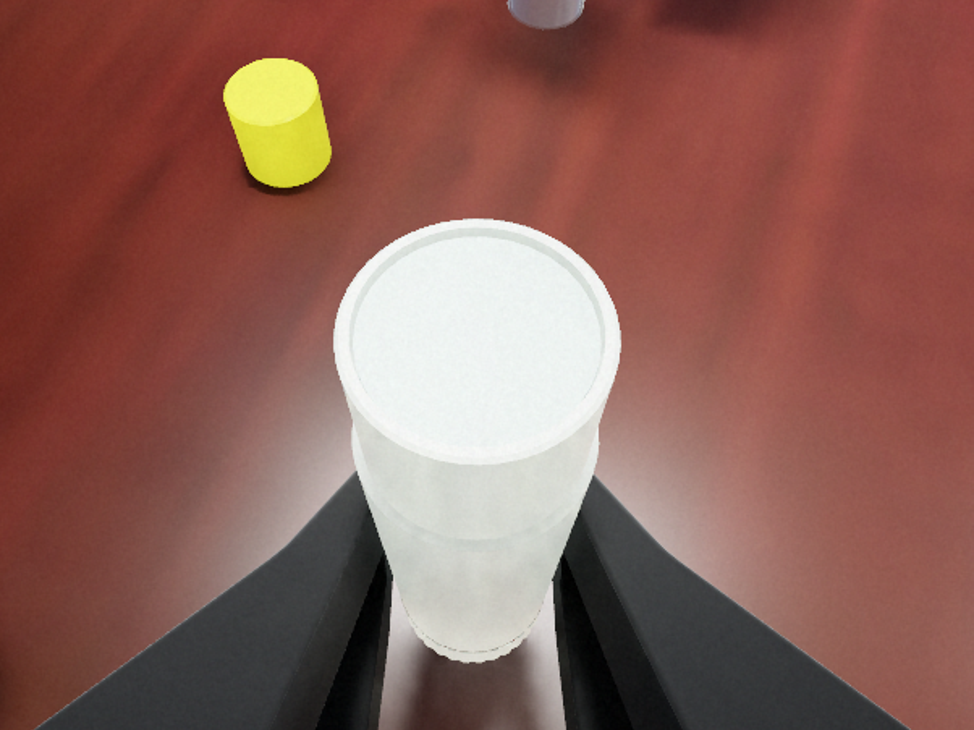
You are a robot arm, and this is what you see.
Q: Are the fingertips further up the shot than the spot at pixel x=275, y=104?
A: no
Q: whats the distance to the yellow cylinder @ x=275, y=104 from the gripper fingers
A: 0.135 m
